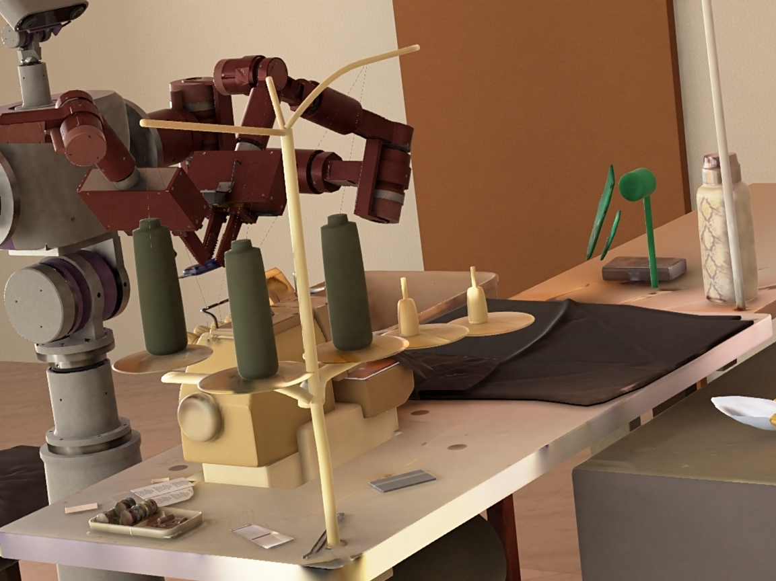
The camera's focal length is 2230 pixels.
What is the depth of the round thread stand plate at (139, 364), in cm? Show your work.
Actual size: about 12.5 cm
Edge pixels: (112, 366), (212, 353)
Size in pixels = sqrt((212 - 112)^2 + (366 - 353)^2) = 101 px
Depth = focal length * actual size / size in pixels = 2230 * 12.5 / 101 = 276.0 cm
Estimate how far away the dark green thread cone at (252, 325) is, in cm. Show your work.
Actual size: about 16.7 cm
Edge pixels: (241, 239), (259, 379)
Size in pixels = sqrt((259 - 241)^2 + (379 - 239)^2) = 141 px
Depth = focal length * actual size / size in pixels = 2230 * 16.7 / 141 = 264.1 cm
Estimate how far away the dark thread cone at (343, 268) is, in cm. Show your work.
Actual size: about 16.9 cm
Edge pixels: (336, 213), (354, 350)
Size in pixels = sqrt((354 - 336)^2 + (350 - 213)^2) = 138 px
Depth = focal length * actual size / size in pixels = 2230 * 16.9 / 138 = 273.1 cm
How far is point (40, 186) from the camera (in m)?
3.338
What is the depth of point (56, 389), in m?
3.499
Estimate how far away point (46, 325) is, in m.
3.434
